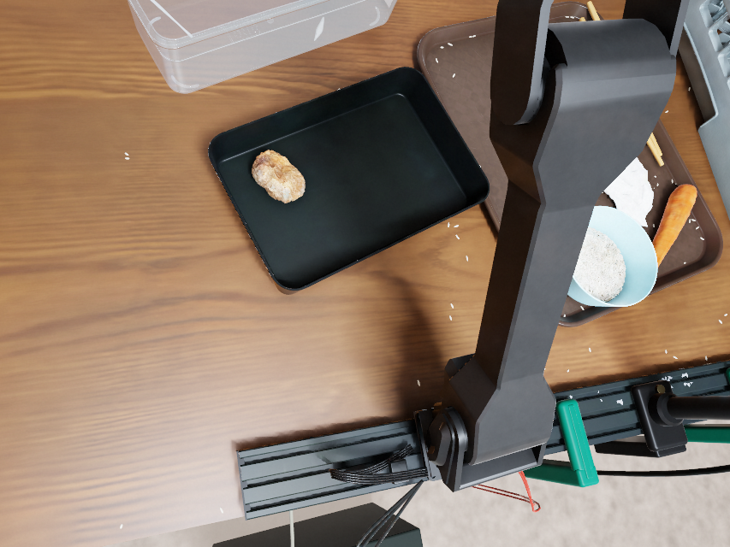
### From the camera, how far is the light blue bowl at (609, 219) (m)? Answer in JSON.
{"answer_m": 0.633}

### What's the 3D distance the light blue bowl at (609, 219) to the orange carrot at (680, 196) (m)? Answer in JSON.
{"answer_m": 0.121}

### Can you tell if the spot at (218, 436) is more than 0.85 m away from the camera? Answer in JSON.
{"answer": false}

### does the spot at (294, 405) sit further than 1 m away from the lens
Answer in JSON.
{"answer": false}

### How much distance separates the camera from the orange carrot at (680, 196) (m)? Answer in JSON.
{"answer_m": 0.676}

### What distance is the black bin at (376, 139) from the camera at (m)? Answer in JSON.
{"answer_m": 0.626}

### Estimate depth: the spot at (666, 276). In m, please. Answer in JSON.
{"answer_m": 0.665}

### Depth estimate for the spot at (16, 289), please. In m, please. Answer in JSON.
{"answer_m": 0.494}

